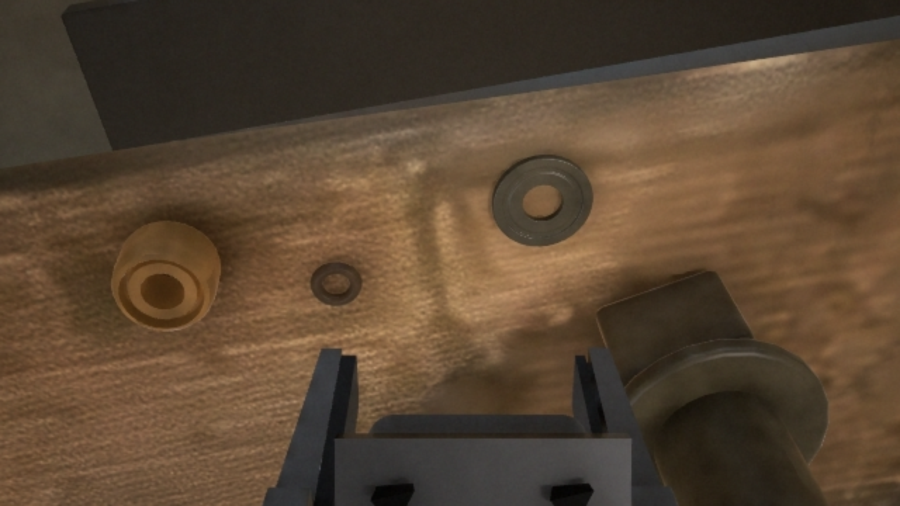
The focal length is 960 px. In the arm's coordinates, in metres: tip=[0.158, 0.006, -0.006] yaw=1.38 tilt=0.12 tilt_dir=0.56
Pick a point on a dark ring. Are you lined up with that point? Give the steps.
Dark ring: pixel (353, 280)
Going straight down, the gripper lands at: (436, 189)
Gap right in the image ≈ -0.024 m
Gap up in the image ≈ -0.026 m
Image right, in the arm's axes = (cos(yaw), sin(yaw)) = (cos(1.38), sin(1.38)) = (0.190, 0.982)
Image up, in the arm's axes = (-sin(yaw), cos(yaw)) = (-0.982, 0.190)
Move = gap right × image right + gap up × image up = -0.024 × (0.190, 0.982) + (-0.026) × (-0.982, 0.190) = (0.021, -0.029) m
Goal = tip + move = (0.158, 0.006) + (0.021, -0.029) = (0.179, -0.023) m
Distance to move = √(0.021² + (-0.029)²) = 0.036 m
Lined up (within 0.02 m)? 0.036 ≥ 0.02, so no
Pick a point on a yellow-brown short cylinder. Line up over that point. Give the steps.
Yellow-brown short cylinder: pixel (182, 250)
Going straight down, the gripper lands at: (436, 189)
Gap right in the image ≈ -0.067 m
Gap up in the image ≈ -0.008 m
Image right, in the arm's axes = (cos(yaw), sin(yaw)) = (cos(1.38), sin(1.38)) = (0.190, 0.982)
Image up, in the arm's axes = (-sin(yaw), cos(yaw)) = (-0.982, 0.190)
Move = gap right × image right + gap up × image up = -0.067 × (0.190, 0.982) + (-0.008) × (-0.982, 0.190) = (-0.005, -0.067) m
Goal = tip + move = (0.158, 0.006) + (-0.005, -0.067) = (0.153, -0.061) m
Distance to move = √((-0.005)² + (-0.067)²) = 0.067 m
Lined up already (within 0.02 m)? 0.067 ≥ 0.02, so no
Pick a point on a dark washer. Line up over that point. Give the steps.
Dark washer: pixel (547, 166)
Going straight down, the gripper lands at: (436, 189)
Gap right in the image ≈ 0.030 m
Gap up in the image ≈ 0.007 m
Image right, in the arm's axes = (cos(yaw), sin(yaw)) = (cos(1.38), sin(1.38)) = (0.190, 0.982)
Image up, in the arm's axes = (-sin(yaw), cos(yaw)) = (-0.982, 0.190)
Move = gap right × image right + gap up × image up = 0.030 × (0.190, 0.982) + 0.007 × (-0.982, 0.190) = (-0.001, 0.031) m
Goal = tip + move = (0.158, 0.006) + (-0.001, 0.031) = (0.157, 0.037) m
Distance to move = √((-0.001)² + 0.031²) = 0.031 m
Lined up already (within 0.02 m)? 0.031 ≥ 0.02, so no
